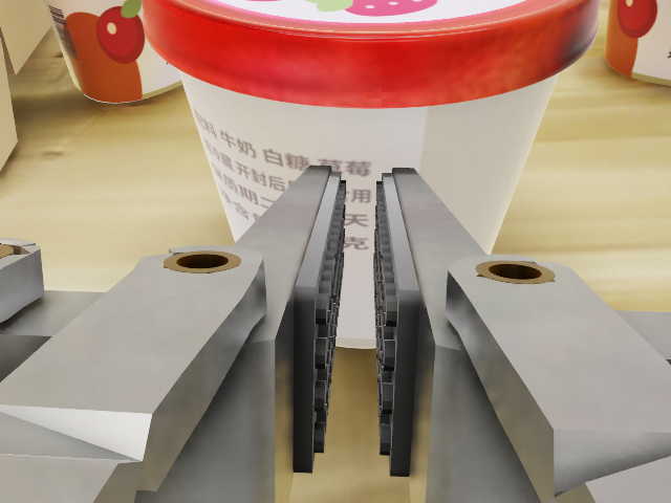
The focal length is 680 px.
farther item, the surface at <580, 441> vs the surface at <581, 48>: The surface at <581, 48>.
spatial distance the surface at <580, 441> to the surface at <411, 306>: 3.5 centimeters.
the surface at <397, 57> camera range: 11.4 centimeters.
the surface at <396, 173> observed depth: 12.7 centimeters.
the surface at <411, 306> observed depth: 6.4 centimeters.
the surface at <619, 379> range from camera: 3.5 centimeters.
